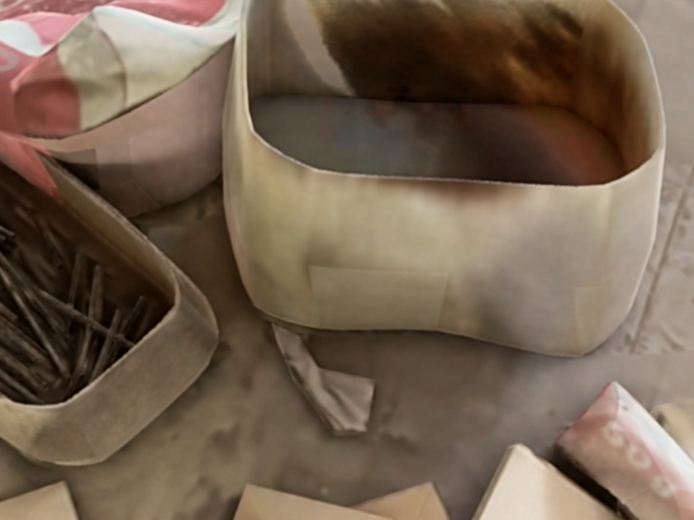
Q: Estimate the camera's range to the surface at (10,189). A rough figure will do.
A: 0.70 m
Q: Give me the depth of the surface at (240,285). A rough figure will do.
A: 0.71 m
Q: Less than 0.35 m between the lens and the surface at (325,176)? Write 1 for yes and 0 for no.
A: 0
